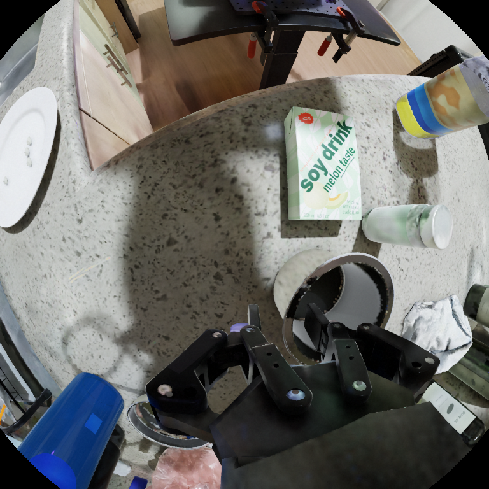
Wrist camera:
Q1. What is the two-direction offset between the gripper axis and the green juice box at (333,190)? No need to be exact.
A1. 0.05 metres to the right, 0.10 metres up

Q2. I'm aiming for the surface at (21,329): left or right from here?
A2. left

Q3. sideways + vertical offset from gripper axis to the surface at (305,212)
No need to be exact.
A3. 0.02 metres to the right, 0.08 metres up

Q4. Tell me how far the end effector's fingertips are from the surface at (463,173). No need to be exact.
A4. 0.44 metres

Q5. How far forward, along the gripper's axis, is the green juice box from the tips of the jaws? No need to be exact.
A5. 0.03 metres

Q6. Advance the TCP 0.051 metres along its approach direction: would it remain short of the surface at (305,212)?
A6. no

